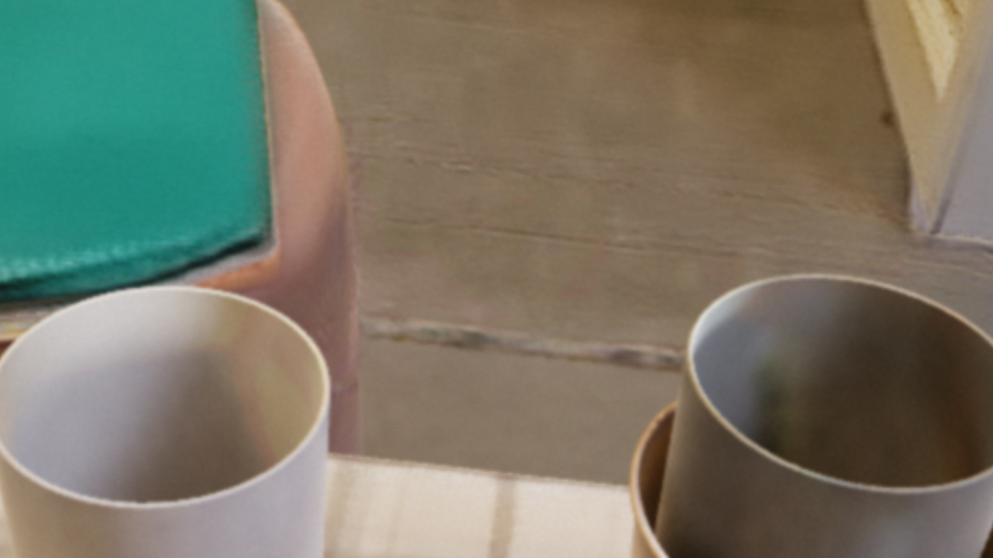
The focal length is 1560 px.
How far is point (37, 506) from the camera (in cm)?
31.7
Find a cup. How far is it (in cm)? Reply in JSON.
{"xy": [178, 434], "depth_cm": 39.1}
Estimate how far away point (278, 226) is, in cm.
65.3
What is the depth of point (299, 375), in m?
0.36
